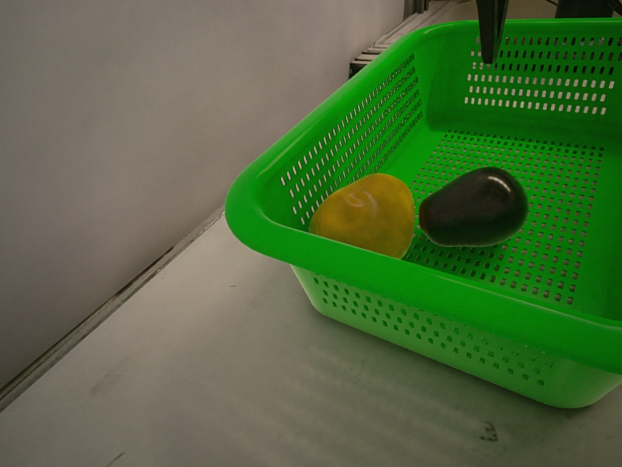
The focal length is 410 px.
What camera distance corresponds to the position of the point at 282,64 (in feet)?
1.69

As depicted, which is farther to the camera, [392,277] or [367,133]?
[367,133]

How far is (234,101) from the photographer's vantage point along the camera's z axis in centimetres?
46.0

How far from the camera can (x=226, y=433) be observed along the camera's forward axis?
0.24 meters

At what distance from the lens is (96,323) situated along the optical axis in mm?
346

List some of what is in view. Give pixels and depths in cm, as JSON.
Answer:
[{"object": "green plastic basket", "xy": [570, 373], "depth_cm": 18.4}, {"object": "dark avocado", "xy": [479, 197], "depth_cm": 27.3}]

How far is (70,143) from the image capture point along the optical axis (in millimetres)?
324

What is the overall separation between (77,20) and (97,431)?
0.948 feet

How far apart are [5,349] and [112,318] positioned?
98mm

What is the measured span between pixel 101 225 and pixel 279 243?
9.46 inches

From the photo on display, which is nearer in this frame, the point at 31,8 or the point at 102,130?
the point at 31,8

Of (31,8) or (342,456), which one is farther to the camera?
(31,8)

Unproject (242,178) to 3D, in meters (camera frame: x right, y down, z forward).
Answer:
(-0.043, -0.035, 0.256)

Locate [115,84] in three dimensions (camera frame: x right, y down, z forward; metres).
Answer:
(-0.163, -0.124, 0.340)

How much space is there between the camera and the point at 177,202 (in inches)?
17.14

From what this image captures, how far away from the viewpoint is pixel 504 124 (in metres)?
0.43

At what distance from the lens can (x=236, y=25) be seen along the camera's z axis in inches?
16.94

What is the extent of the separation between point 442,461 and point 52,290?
330 millimetres
